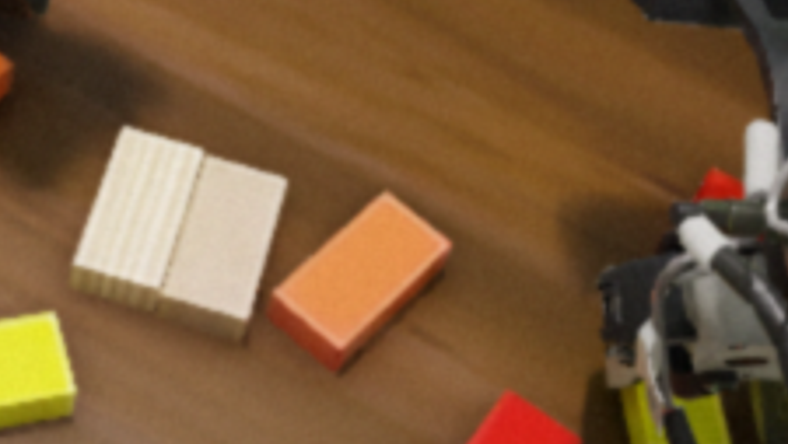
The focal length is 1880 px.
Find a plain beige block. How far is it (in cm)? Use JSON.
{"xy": [222, 267], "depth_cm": 61.0}
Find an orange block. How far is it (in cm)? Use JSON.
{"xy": [341, 274], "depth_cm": 61.6}
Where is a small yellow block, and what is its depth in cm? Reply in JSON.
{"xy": [19, 379], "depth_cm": 57.1}
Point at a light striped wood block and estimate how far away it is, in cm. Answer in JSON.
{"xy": [127, 197], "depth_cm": 62.2}
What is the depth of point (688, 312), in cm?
51.2
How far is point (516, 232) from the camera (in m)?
0.658
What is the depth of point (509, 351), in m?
0.625
